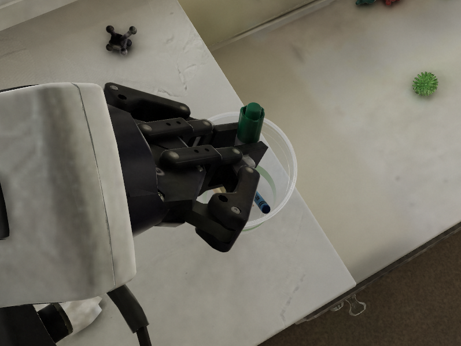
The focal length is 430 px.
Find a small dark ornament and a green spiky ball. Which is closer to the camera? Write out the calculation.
Small dark ornament: pixel (118, 40), depth ~ 49.1 cm
Green spiky ball: pixel (425, 81), depth ~ 69.7 cm
Comparison: 49.1 < 69.7
Closer to the camera: small dark ornament
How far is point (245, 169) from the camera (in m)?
0.27
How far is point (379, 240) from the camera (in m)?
0.64
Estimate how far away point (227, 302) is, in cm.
39.9
